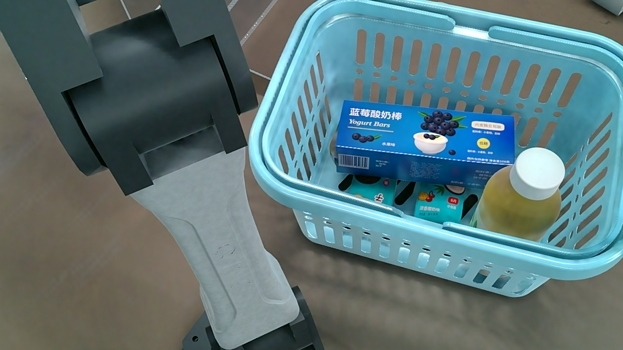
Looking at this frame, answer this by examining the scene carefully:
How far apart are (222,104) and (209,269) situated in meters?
0.130

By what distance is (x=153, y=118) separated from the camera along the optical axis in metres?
0.278

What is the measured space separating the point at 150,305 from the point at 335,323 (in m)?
0.195

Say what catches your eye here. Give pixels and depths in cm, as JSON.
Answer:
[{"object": "blue box", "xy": [466, 151], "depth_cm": 60.5}, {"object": "light blue plastic basket", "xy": [320, 201], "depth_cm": 49.1}]

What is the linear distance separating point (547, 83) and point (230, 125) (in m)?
0.568

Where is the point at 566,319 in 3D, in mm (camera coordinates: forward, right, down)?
(615, 256, 146)

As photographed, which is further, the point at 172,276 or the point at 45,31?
the point at 172,276

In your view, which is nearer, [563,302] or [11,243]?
[563,302]

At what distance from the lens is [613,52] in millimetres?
551

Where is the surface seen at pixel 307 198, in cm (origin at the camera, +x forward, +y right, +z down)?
(49.3, -0.3, 1.9)

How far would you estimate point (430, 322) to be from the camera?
620mm

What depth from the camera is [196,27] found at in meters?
0.267

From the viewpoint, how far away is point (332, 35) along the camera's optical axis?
61.7cm

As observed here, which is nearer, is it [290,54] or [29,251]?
[290,54]

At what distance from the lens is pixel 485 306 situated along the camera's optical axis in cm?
62.5

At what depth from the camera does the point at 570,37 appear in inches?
22.06

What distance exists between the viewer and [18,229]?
693 millimetres
